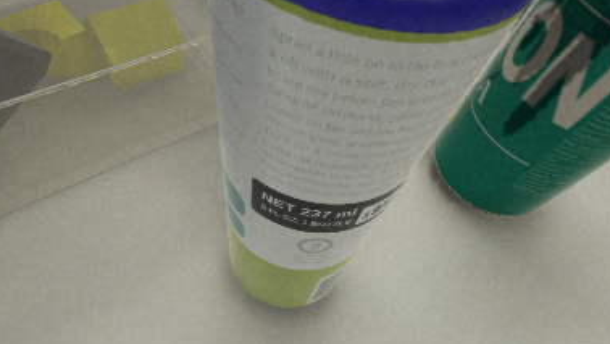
Quick one: depth of the point at <562, 120>? Answer in centimetres. Round it.

14

Quick one: depth of the point at <92, 204>? Answer in centimetres. Round it.

17

Quick one: depth of the point at <593, 217>? Answer in centimetres. Round it.

21

Quick one: depth of the point at <270, 262>? Answer in centimetres. Round it.

11

Quick one: depth of the point at <534, 270>? Answer in centimetres. Round it.

18

Quick one: depth of the point at <460, 267>? Answer in centimetres. Round it.

18

